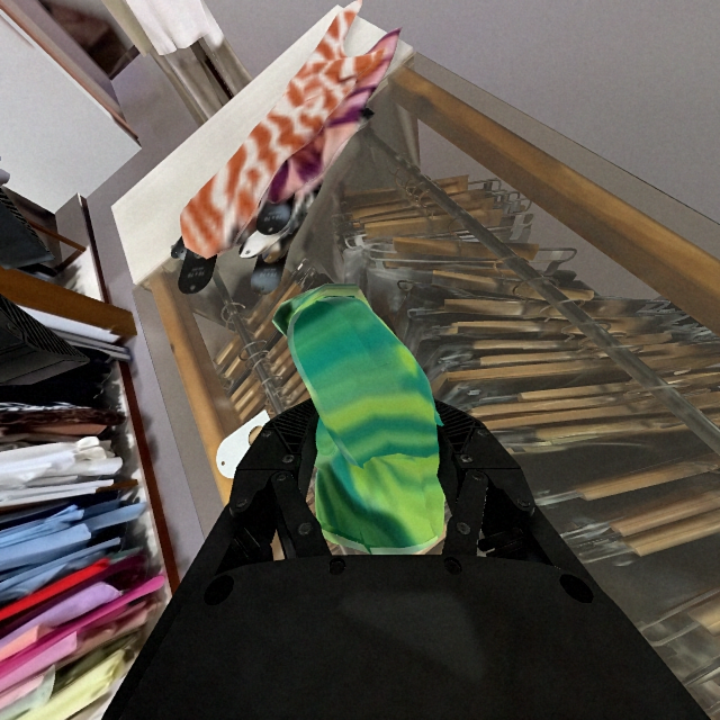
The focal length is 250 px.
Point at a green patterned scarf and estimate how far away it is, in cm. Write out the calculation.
Location: (339, 366)
Edges: (316, 430), (435, 403)
Apparent size = sqrt((435 - 316)^2 + (430 - 403)^2) = 122 px
Physical size: about 6.7 cm
Distance = focal length * physical size / apparent size = 250 * 6.7 / 122 = 13.7 cm
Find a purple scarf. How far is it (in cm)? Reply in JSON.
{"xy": [352, 108], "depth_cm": 37.3}
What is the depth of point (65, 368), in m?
0.137
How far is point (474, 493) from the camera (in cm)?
8.9
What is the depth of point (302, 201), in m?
0.358
